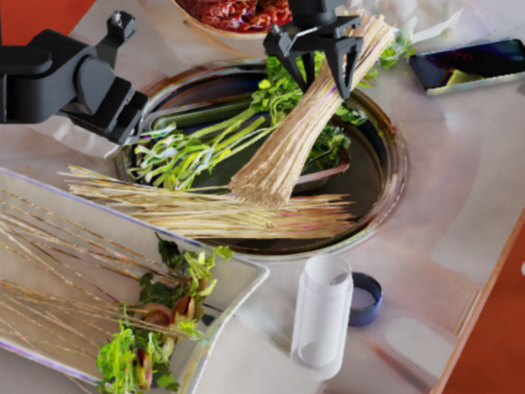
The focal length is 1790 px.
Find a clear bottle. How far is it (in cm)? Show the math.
Location: (333, 309)
Edge pixels: (295, 313), (347, 319)
Span in the image = √((347 - 295)² + (319 - 313)²) = 52 px
Actual span ≈ 6.1 cm
Distance = focal length × actual span / span in the image = 1790 × 6.1 / 52 = 210.0 cm
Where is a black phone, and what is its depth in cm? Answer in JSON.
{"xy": [483, 60], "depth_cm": 255.8}
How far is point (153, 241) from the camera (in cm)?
224.7
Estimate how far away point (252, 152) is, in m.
2.518
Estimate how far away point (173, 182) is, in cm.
238.1
